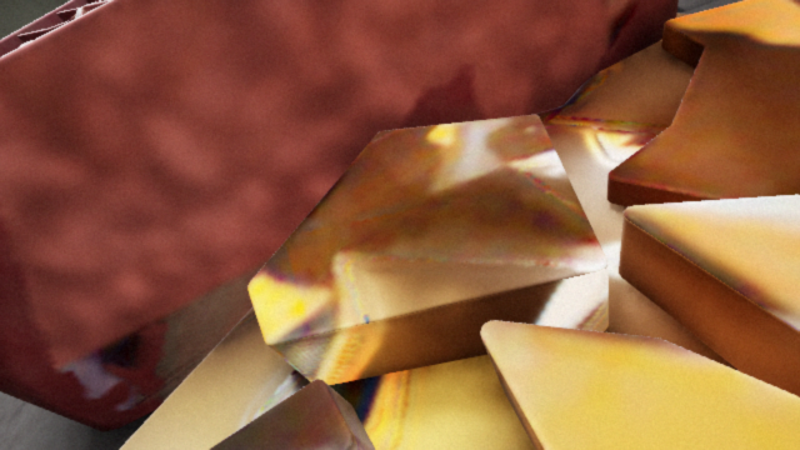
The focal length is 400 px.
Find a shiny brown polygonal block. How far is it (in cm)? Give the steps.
Pixel: (471, 224)
Edges: (253, 277), (585, 213)
Apparent span = sqrt((585 - 253)^2 + (277 - 213)^2) = 338 px
Physical span: about 6.9 cm
Distance from the camera = focal length * physical span / apparent span = 400 * 6.9 / 338 = 8.2 cm
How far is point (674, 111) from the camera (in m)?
0.11
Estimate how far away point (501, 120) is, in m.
0.10
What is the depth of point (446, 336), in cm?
7.5
